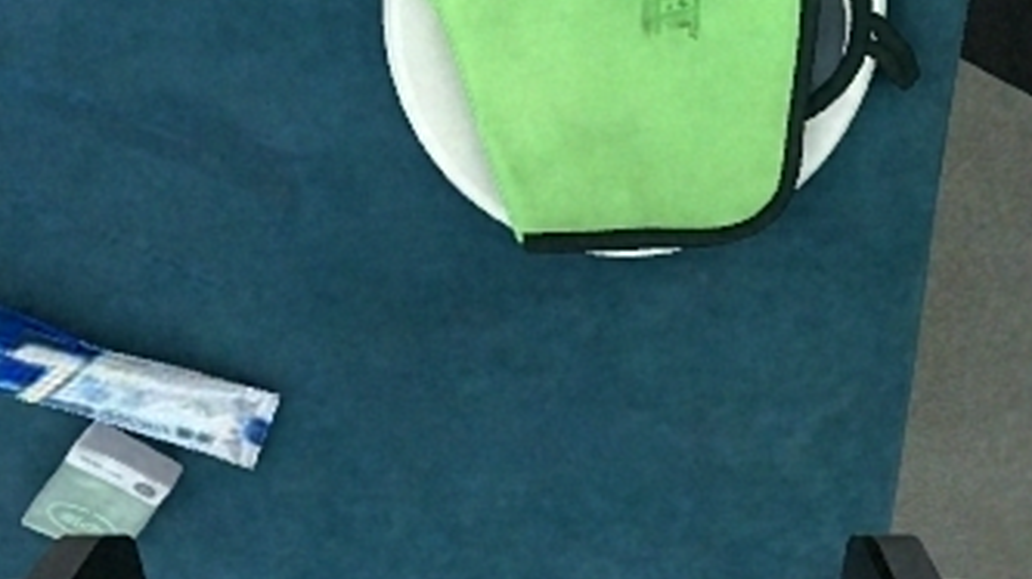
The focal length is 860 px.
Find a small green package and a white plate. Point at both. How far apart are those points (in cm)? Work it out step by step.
Small green package: at (88, 493), depth ~ 45.9 cm
White plate: at (432, 78), depth ~ 36.8 cm
Gap across the image ~ 28.2 cm
Depth gap = 45.9 - 36.8 = 9.1 cm
Straight-line distance = sqrt(gap across the image**2 + depth gap**2) = sqrt(28.2**2 + 9.1**2) = 29.6 cm
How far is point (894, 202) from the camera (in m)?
0.407
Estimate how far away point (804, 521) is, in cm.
49.5
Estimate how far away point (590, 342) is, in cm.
44.3
